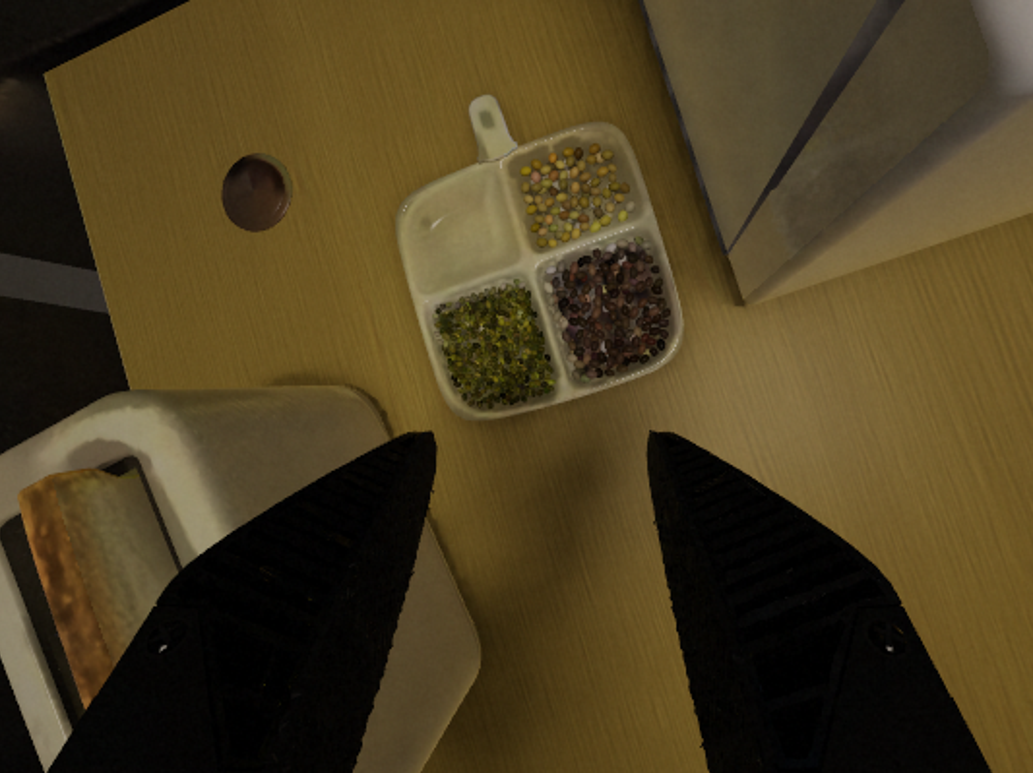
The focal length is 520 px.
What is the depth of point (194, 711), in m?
0.06
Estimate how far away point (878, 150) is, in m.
0.13
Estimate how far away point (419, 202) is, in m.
0.35
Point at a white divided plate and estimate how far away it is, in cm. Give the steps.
Position in the image: (456, 227)
Edge pixels: (487, 95), (574, 398)
Apparent size = √((574 − 487)² + (398 − 95)²) = 315 px
Physical size ≈ 20.3 cm
Depth = focal length × physical size / apparent size = 520 × 20.3 / 315 = 33.5 cm
